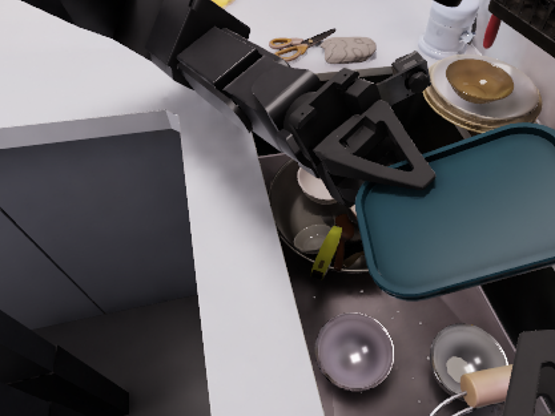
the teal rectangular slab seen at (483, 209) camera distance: 23.1 cm
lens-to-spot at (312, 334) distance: 62.7 cm
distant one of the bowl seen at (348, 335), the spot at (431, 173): the bowl seen at (348, 335)
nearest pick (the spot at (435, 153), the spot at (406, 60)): the spot at (435, 153)
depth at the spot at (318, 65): 78.2 cm
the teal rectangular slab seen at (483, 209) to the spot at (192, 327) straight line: 97.7 cm
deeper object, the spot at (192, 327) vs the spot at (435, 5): the spot at (192, 327)
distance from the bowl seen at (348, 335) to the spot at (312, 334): 6.1 cm
